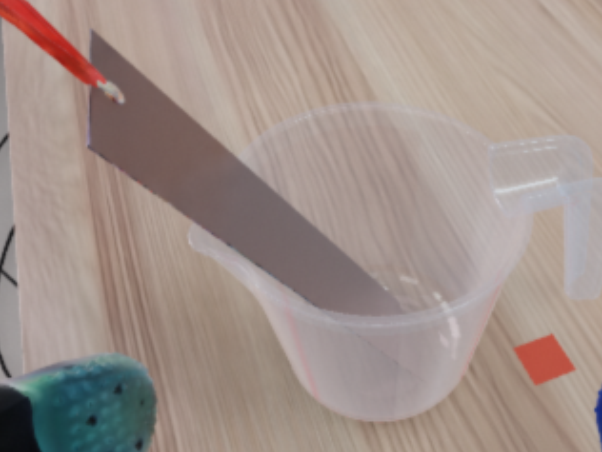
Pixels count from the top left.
distance from camera to the empty clear measuring cup at (399, 199) - 22.5 cm.
estimated 3D distance, the thin rectangular slab at (286, 248) to the empty clear measuring cup at (399, 199) - 6.8 cm.
measured depth of pixel (501, 298) - 24.5 cm.
pixel (14, 285) camera range - 128.2 cm.
the thin rectangular slab at (286, 248) distance from lens - 17.5 cm.
pixel (18, 184) z distance from camera - 34.0 cm.
